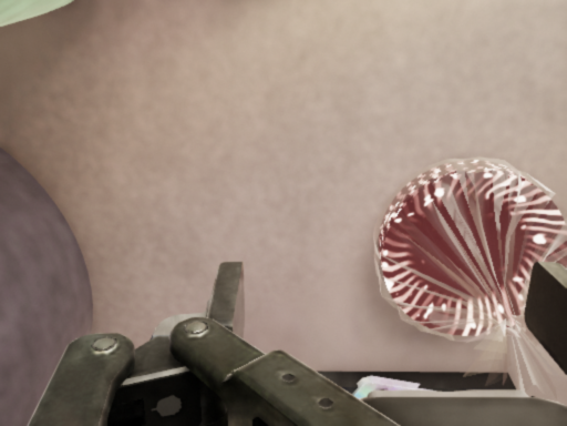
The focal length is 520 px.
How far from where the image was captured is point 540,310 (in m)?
0.151

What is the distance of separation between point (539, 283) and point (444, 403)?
76mm

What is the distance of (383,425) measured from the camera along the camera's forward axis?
7.8 cm

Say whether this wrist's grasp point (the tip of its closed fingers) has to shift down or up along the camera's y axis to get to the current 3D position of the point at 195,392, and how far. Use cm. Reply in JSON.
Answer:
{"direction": "down", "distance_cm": 1.9}

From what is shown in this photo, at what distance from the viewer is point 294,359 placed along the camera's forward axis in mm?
95

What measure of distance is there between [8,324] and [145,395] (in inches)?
12.82

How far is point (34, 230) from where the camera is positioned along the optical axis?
0.456 metres

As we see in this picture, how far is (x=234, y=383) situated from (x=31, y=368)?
0.371 m

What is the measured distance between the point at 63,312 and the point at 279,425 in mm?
435

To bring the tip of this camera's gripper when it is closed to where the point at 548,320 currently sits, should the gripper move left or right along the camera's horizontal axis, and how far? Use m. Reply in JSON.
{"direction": "right", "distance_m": 0.044}

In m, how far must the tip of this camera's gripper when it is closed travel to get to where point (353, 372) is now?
0.410

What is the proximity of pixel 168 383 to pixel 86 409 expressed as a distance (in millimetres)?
22

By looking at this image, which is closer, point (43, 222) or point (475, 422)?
point (475, 422)

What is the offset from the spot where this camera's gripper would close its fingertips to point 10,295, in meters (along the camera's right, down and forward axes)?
(-0.238, 0.043, 0.220)

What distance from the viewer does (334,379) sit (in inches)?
21.27

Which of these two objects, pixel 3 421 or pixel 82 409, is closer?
pixel 82 409

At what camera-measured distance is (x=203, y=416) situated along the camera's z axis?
0.113m

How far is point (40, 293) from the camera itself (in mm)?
431

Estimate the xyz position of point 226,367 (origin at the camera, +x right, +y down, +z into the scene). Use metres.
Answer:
(-0.011, 0.029, 0.099)

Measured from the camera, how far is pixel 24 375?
38.9 cm

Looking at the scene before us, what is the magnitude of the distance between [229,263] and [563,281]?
9.3cm

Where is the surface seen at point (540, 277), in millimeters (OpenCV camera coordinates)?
(75, 19, 151)

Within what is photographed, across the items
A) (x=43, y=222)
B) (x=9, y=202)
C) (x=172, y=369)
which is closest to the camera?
(x=172, y=369)

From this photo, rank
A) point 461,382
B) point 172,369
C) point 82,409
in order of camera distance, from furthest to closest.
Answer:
1. point 461,382
2. point 172,369
3. point 82,409

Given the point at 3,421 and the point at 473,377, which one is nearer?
the point at 3,421

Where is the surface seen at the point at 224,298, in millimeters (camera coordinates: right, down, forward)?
(-15, 22, 131)

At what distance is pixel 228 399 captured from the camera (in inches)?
3.74
